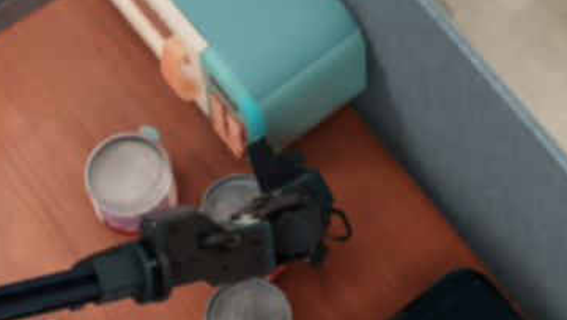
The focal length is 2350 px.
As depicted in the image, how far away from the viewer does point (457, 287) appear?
1.72 meters

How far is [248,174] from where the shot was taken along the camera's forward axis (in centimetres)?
171.8

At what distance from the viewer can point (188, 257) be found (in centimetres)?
153.4

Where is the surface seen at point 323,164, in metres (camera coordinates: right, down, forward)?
(0.031, 0.004, 1.806)

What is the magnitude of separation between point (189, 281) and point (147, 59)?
34.4 centimetres

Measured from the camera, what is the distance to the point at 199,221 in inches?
60.39

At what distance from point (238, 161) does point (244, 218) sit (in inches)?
9.73

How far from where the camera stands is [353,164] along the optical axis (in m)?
1.80

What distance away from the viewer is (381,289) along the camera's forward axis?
1.77 meters

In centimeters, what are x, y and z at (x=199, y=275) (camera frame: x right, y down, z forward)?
(-5.5, 7.5, 153.9)

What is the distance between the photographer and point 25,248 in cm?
179.4

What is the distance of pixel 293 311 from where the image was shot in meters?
1.77

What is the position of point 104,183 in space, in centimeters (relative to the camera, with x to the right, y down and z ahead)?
(-13.4, 1.8, 175.8)

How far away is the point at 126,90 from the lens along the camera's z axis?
6.008ft

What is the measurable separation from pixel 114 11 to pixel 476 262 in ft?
1.14
